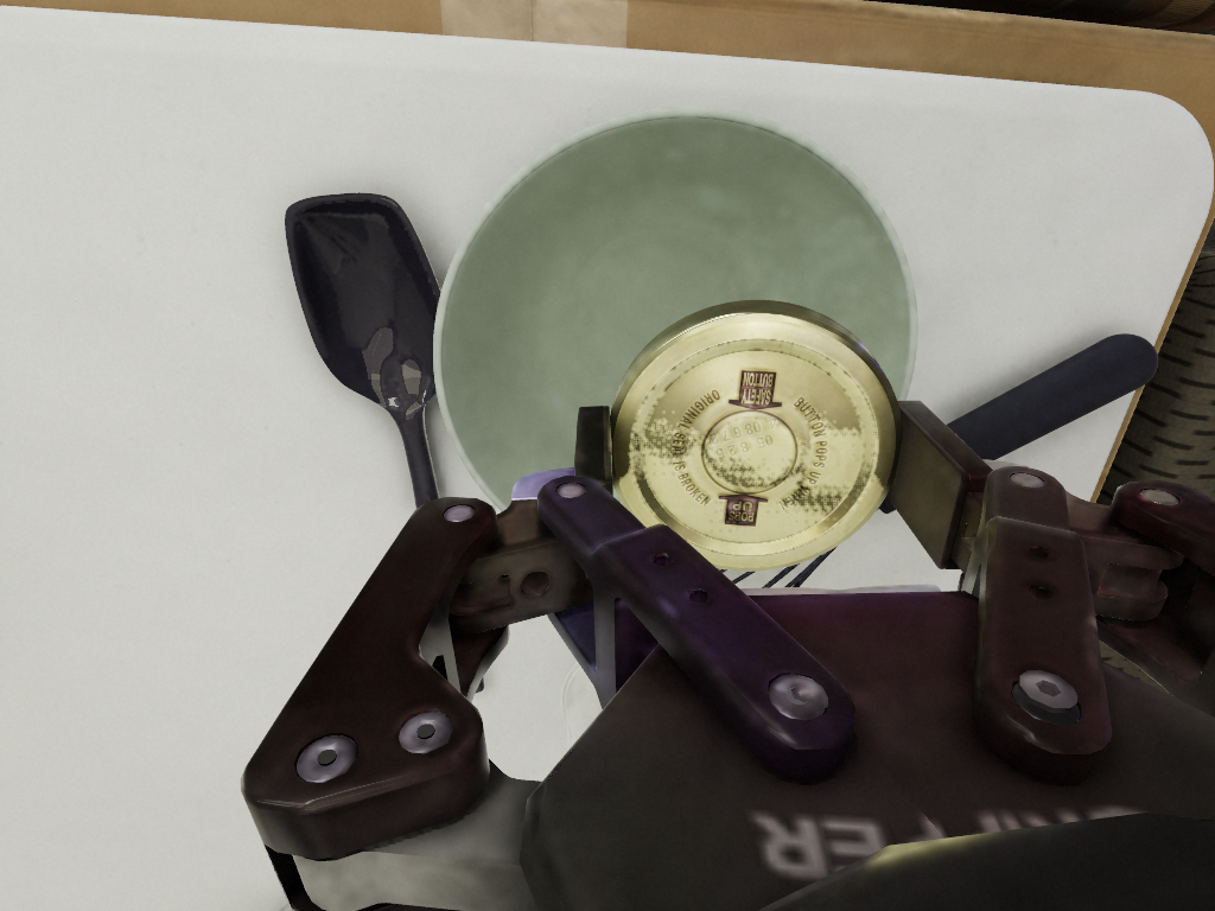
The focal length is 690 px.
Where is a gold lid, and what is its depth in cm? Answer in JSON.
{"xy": [802, 418], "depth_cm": 15.2}
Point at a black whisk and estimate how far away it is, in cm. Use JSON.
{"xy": [1113, 367], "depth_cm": 27.3}
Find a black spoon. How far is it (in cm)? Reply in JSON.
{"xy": [383, 333], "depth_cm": 27.6}
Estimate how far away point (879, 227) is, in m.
0.198
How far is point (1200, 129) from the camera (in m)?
0.258
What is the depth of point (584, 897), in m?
0.061
